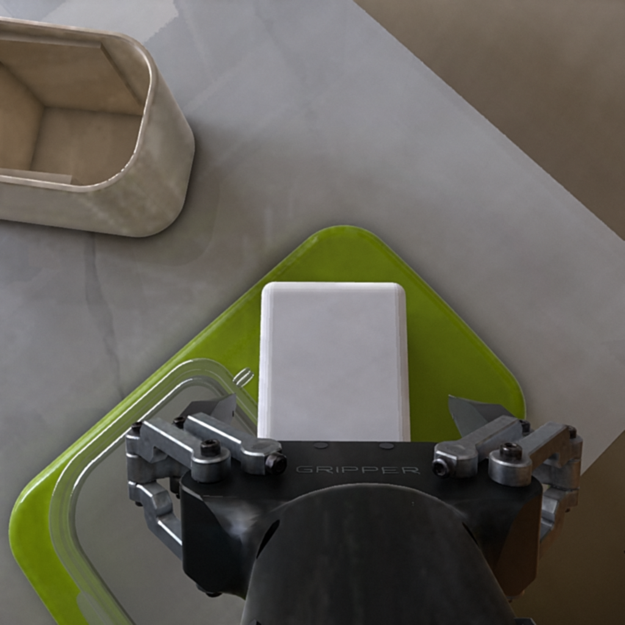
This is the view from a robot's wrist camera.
Query: How far does the camera sit from the surface at x=25, y=242?
A. 90 centimeters
B. 60 centimeters
C. 40 centimeters
Result: C
Query: Is it the surface at x=462, y=526 or the surface at x=597, y=273 that's farther from the camera?
A. the surface at x=462, y=526
B. the surface at x=597, y=273
Result: B
Query: The surface at x=462, y=526 and the surface at x=25, y=242: distance?
A. 89 centimeters
B. 44 centimeters
Result: B
Query: Along the viewing direction, how far away is the surface at x=465, y=559?
A. 21 centimeters
B. 15 centimeters
C. 7 centimeters
D. 10 centimeters
Result: C
Query: How far into the scene is the surface at x=368, y=57, counting from the camera?
A. 63 centimeters
B. 42 centimeters
Result: B
